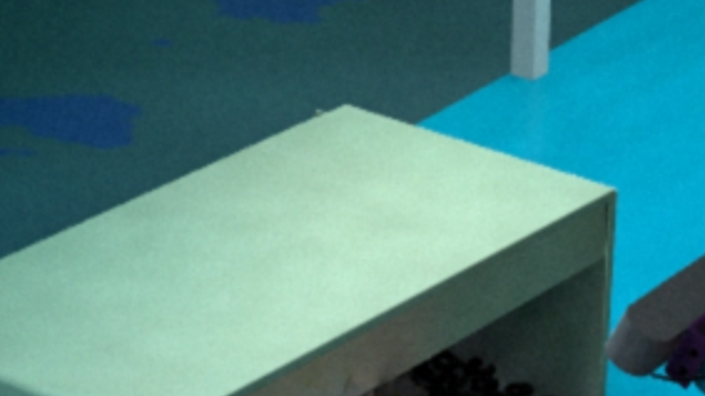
<question>For this image, determine the depth of point (407, 280). (in feet) No need to be exact. Just the number.</question>
<answer>11</answer>
<question>For this image, is point (469, 185) less than 8ft away from the camera? (yes/no)</question>
<answer>no</answer>
<question>camera to point (442, 379) distance pls
(in feet) No need to be exact. Just the number.</question>
<answer>12</answer>
